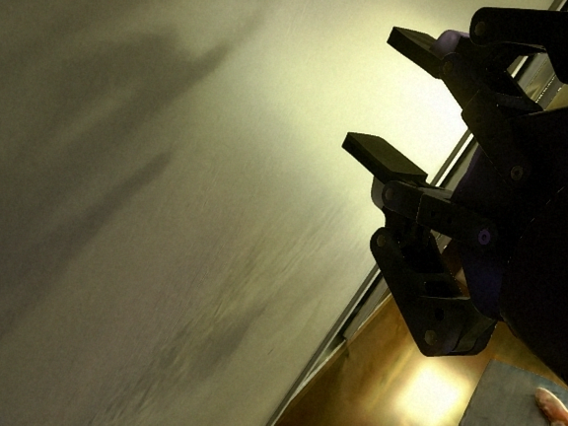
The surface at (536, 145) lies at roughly 296 millimeters from the camera.
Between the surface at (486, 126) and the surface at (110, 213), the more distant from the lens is the surface at (110, 213).
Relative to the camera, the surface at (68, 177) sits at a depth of 319 millimeters.
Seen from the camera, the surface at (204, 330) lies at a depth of 694 millimeters.
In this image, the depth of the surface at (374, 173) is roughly 366 millimeters.
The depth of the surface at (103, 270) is 411 millimeters.
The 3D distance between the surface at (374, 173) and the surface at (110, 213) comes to 116 millimeters.
